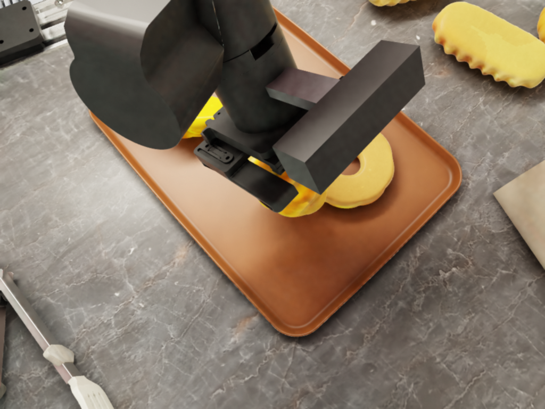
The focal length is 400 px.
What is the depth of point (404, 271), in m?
0.41
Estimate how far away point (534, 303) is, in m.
0.40
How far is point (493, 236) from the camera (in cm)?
42.0
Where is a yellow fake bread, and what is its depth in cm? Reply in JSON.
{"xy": [510, 48], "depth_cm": 45.2}
